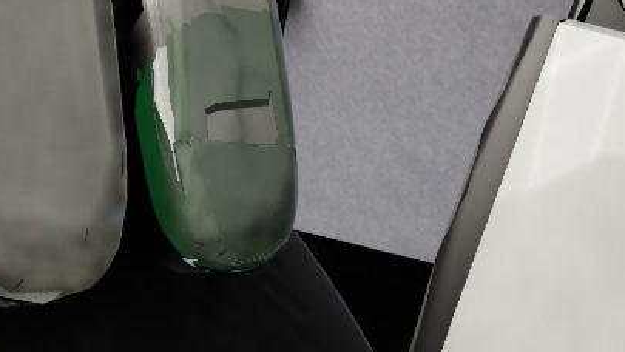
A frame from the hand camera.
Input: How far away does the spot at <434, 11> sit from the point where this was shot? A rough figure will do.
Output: 26 centimeters
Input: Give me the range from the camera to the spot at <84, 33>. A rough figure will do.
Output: 6 centimeters
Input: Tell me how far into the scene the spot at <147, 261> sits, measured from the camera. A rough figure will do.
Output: 10 centimeters
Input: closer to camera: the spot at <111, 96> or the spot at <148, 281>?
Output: The spot at <111, 96>
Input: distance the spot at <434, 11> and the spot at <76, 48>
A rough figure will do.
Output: 21 centimeters
